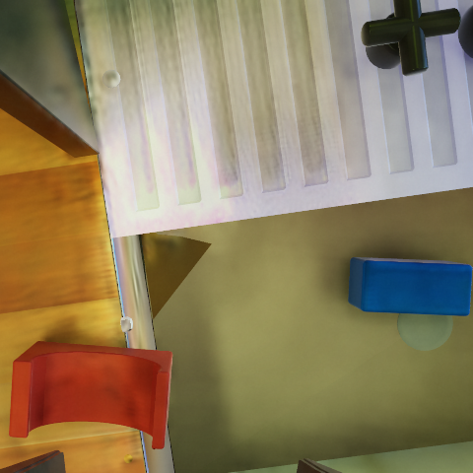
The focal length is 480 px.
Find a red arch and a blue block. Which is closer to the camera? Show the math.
Red arch: at (88, 371), depth ~ 19.8 cm
Blue block: at (432, 298), depth ~ 26.8 cm
Depths: 19.8 < 26.8
Closer to the camera: red arch
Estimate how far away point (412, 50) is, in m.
0.18
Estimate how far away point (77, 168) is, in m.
0.21
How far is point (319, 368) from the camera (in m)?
0.30
